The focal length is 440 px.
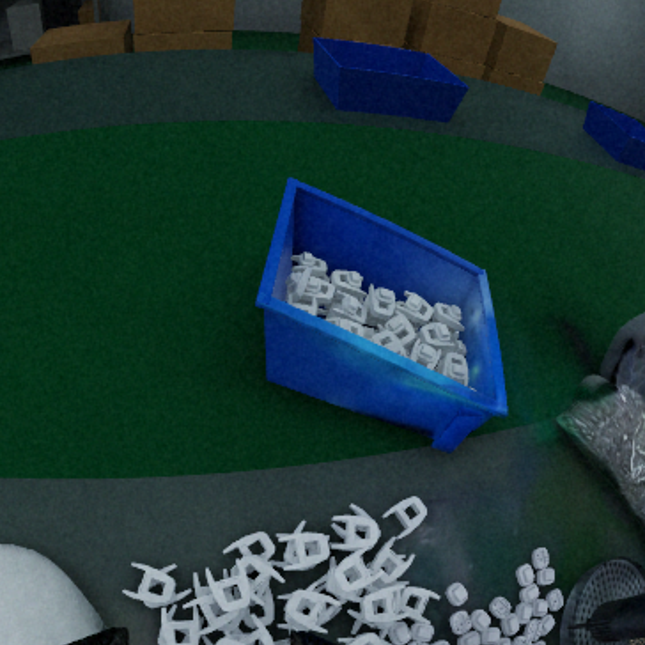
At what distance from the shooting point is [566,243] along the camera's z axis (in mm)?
566

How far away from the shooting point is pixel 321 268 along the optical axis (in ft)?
1.216

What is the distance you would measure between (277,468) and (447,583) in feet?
0.501

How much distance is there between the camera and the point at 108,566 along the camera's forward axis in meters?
0.227

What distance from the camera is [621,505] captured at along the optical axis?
1.099 feet

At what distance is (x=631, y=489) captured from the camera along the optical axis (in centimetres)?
32.0

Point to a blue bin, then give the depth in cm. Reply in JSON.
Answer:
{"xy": [307, 339], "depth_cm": 29.3}

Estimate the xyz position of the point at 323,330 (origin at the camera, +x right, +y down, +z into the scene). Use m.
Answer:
(0.001, 0.005, 0.277)

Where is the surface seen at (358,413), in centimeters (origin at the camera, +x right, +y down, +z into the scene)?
(2.9, 7.0, 33.8)

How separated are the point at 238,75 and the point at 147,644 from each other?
0.809 m

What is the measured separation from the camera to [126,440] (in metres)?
0.282

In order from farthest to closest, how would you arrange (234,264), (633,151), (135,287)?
(633,151), (234,264), (135,287)

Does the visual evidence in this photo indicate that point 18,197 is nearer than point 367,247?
No

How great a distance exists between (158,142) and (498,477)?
0.540m

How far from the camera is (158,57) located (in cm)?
71.2

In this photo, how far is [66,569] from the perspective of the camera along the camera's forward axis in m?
0.216

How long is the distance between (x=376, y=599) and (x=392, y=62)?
846 millimetres

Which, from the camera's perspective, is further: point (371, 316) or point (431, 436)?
point (371, 316)
